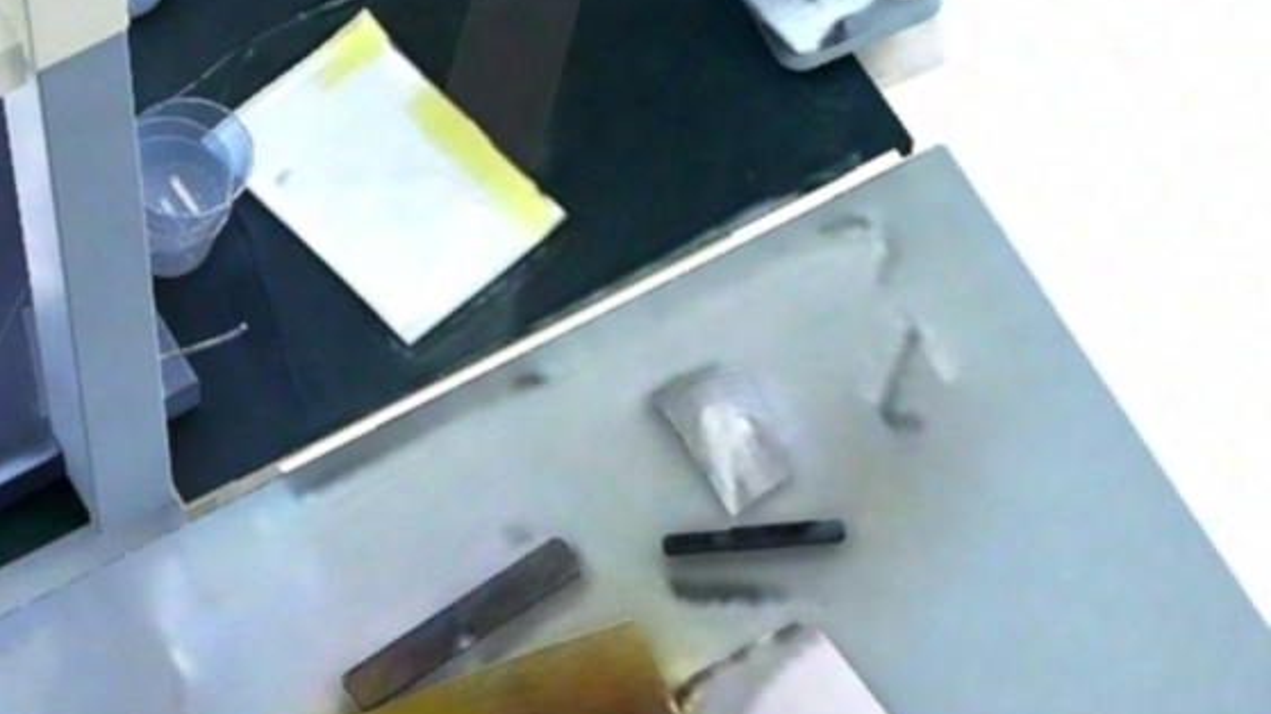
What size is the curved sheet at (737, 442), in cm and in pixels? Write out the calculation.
Physical size ≈ 6.7 cm
Edge pixels: (693, 377), (768, 489)
Size in the image = sqrt((768 - 693)^2 + (489 - 377)^2) = 135 px
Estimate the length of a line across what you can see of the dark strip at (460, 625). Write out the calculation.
Physical size ≈ 12.6 cm
Edge pixels: (350, 697), (572, 553)
Size in the image = sqrt((572 - 350)^2 + (697 - 553)^2) = 265 px
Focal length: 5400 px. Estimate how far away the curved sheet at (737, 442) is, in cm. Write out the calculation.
Depth = focal length * physical size / size in the image = 5400 * 6.7 / 135 = 268.0 cm
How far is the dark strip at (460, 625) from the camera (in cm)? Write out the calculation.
Depth = focal length * physical size / size in the image = 5400 * 12.6 / 265 = 256.8 cm
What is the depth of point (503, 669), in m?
2.495
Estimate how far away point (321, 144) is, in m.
2.613
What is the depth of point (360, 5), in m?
2.650
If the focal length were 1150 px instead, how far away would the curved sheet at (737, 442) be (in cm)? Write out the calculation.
Depth = focal length * physical size / size in the image = 1150 * 6.7 / 135 = 57.1 cm
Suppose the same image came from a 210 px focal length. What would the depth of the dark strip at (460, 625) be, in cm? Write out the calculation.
Depth = focal length * physical size / size in the image = 210 * 12.6 / 265 = 10.0 cm
